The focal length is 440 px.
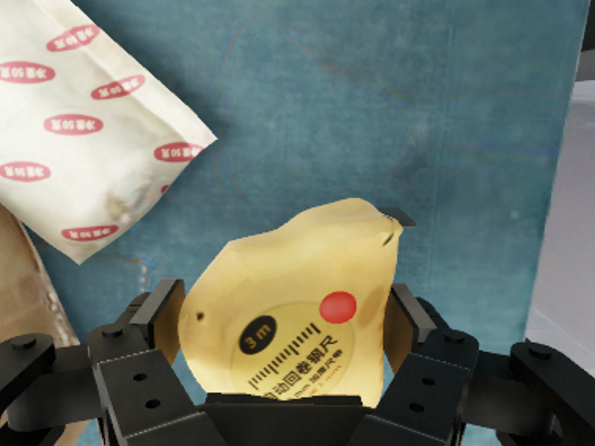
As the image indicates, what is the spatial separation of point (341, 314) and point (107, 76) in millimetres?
149

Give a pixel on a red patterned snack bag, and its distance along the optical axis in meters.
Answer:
(101, 126), 0.189 meters

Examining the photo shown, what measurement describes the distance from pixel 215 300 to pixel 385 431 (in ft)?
0.24

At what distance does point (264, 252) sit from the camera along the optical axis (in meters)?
0.13

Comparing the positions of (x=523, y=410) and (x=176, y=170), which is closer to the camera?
(x=523, y=410)

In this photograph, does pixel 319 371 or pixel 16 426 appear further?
pixel 319 371

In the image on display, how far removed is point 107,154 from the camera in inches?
7.44

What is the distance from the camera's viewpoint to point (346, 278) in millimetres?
124

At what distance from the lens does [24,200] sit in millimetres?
194

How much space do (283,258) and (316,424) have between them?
0.184 feet

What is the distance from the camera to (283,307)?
0.12 m

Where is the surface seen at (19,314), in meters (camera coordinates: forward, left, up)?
(0.199, 0.130, -0.043)

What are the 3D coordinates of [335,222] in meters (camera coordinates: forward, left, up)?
(0.128, -0.011, 0.000)

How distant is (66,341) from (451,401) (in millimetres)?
214

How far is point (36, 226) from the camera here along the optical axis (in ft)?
0.65

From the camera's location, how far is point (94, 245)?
0.21 meters

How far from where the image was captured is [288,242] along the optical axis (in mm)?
130

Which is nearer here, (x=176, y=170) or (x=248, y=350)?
(x=248, y=350)
